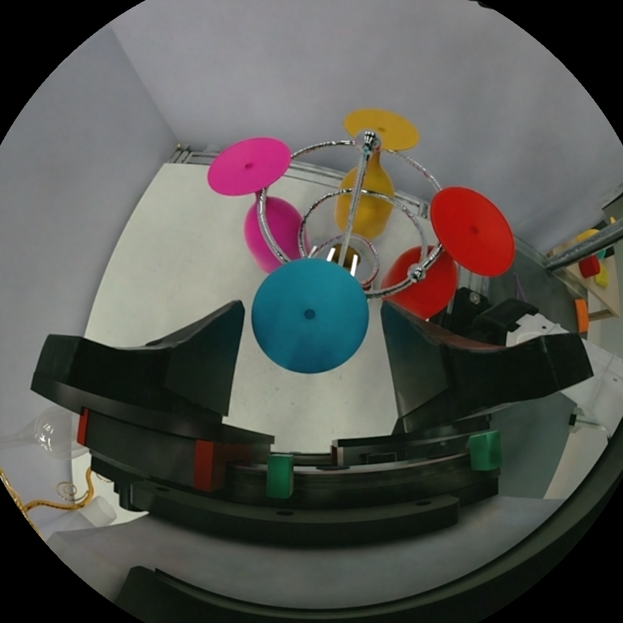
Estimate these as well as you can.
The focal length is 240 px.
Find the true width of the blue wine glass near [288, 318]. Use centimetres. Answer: 7.5 centimeters
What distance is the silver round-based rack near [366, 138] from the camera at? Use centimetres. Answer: 9.6 centimeters
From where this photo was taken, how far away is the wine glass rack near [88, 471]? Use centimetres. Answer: 19.7 centimeters
